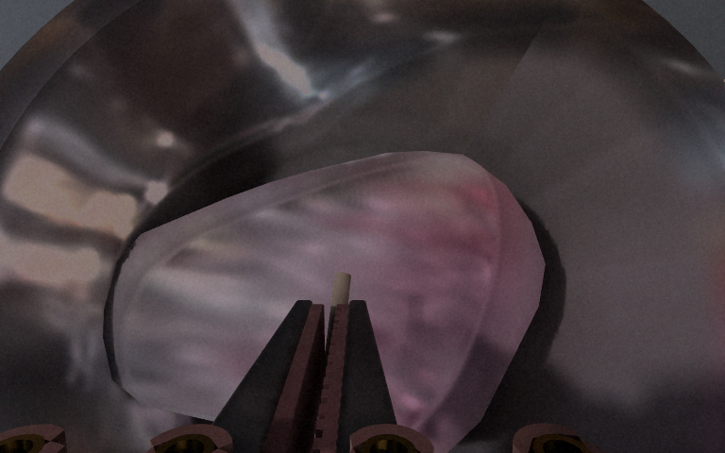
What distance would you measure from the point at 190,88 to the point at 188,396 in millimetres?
124

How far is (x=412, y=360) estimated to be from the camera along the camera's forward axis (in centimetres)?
15.6

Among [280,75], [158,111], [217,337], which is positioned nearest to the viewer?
[217,337]

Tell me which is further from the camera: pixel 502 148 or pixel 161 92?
pixel 502 148

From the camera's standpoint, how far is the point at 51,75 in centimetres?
14.9

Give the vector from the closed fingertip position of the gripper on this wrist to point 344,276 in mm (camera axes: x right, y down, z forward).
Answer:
(3, -15, 14)

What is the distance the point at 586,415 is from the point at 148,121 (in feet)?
0.677

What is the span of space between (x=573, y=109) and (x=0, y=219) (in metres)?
0.209

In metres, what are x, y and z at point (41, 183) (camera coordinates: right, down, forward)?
(-0.111, -0.015, 0.151)

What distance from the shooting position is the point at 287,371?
7.5 centimetres

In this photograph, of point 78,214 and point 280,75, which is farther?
point 280,75

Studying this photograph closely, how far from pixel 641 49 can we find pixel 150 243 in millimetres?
195

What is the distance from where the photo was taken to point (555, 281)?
20.4cm

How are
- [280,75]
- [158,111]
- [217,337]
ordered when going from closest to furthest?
[217,337]
[158,111]
[280,75]

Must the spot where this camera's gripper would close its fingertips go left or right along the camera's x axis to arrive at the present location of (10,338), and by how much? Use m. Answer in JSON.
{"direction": "left", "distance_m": 0.102}

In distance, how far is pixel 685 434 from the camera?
0.129 meters

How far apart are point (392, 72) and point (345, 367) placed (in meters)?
0.167

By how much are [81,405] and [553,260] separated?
0.199 metres

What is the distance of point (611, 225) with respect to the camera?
0.575 feet

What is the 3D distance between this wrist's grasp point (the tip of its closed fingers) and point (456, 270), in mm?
71

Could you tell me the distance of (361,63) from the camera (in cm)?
20.7

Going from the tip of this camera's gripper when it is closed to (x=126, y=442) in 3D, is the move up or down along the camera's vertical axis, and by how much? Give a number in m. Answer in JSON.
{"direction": "down", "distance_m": 0.047}

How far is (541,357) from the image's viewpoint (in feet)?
0.650

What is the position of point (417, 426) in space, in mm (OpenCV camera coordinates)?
(19, 69, 151)

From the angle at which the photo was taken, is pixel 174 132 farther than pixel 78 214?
Yes

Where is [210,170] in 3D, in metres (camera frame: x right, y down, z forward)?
(-0.076, -0.028, 0.217)

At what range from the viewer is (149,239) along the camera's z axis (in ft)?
0.584
